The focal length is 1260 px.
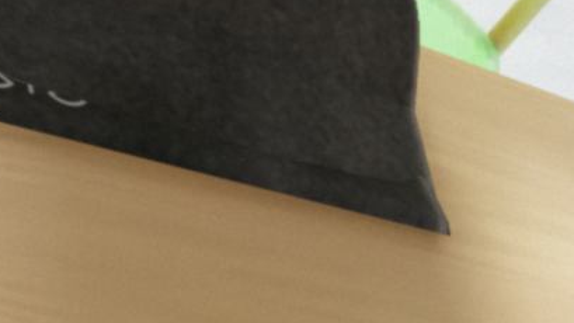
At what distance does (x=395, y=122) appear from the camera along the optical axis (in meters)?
0.512

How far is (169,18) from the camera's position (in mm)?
466

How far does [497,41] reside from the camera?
142.0 cm

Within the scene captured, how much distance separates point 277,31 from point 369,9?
50mm

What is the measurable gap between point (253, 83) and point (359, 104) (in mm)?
53

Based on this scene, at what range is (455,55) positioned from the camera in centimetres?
134.5

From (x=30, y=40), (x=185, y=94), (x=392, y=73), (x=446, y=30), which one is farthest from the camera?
(x=446, y=30)

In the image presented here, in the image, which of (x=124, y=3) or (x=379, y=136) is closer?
(x=124, y=3)

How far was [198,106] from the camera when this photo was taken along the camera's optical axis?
44.8 centimetres

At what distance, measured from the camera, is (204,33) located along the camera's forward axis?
474 mm

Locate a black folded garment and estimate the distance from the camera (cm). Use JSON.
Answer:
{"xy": [125, 59], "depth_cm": 44.1}

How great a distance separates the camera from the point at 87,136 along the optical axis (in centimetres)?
40.9

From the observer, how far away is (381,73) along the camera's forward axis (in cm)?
52.0

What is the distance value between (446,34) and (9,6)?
98.8 centimetres

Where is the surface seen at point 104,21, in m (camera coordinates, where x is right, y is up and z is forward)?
(-0.065, 0.050, 0.447)

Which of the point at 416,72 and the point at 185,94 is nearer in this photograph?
the point at 185,94

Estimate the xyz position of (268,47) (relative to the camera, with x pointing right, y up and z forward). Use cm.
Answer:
(-0.7, 4.5, 49.0)

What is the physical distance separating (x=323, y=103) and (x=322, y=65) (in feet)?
0.064
